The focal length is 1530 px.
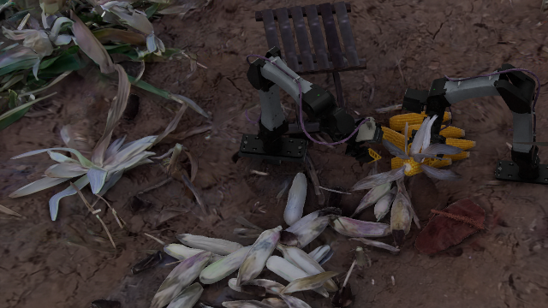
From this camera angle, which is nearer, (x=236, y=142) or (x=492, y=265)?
(x=492, y=265)

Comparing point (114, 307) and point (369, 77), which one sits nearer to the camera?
point (114, 307)

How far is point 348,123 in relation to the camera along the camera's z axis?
14.013 ft

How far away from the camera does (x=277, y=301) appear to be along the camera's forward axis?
14.807ft

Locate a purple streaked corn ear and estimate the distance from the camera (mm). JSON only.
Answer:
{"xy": [366, 229], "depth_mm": 4652}

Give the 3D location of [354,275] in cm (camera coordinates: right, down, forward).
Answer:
(24.1, 36.4, 460.1)

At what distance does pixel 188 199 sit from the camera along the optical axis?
15.878 ft

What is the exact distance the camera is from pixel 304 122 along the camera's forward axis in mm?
4970

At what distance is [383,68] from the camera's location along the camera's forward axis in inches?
200.71

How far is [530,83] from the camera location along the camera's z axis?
4393 millimetres

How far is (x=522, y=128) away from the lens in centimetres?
448.5

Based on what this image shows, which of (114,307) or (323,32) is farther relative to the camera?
(323,32)

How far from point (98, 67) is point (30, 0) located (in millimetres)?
375

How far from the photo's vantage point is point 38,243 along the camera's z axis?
4.745m

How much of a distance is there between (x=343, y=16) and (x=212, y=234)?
0.817 m

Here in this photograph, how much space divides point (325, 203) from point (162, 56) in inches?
32.91

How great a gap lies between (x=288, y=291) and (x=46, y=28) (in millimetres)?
1403

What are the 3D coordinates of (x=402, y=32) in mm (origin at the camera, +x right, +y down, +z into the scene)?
(436, -410, 5180)
